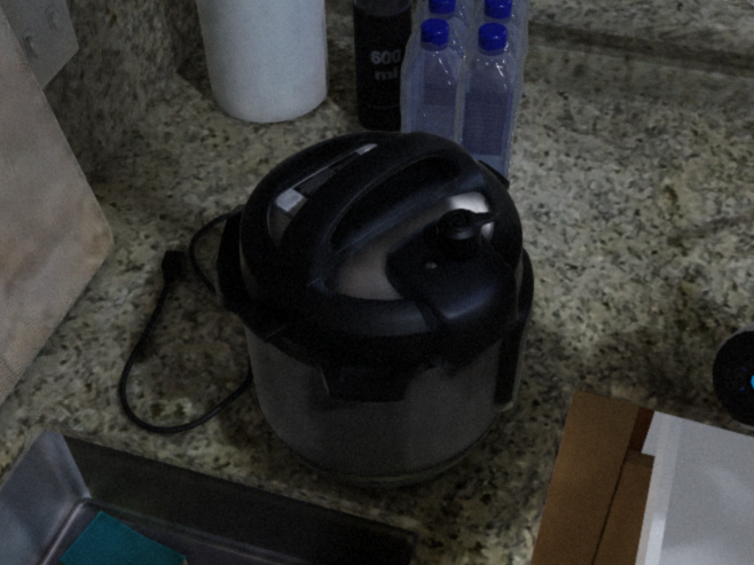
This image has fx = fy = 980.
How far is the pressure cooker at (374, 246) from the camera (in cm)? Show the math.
Real size: about 21.8 cm
Edges: (239, 241), (522, 253)
Size in pixels = sqrt((522 - 239)^2 + (253 - 241)^2) = 283 px
Distance = focal length * real size / size in pixels = 980 * 21.8 / 283 = 75.5 cm
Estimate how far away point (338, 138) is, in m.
0.820
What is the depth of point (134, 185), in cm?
117.2
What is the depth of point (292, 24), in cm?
115.0
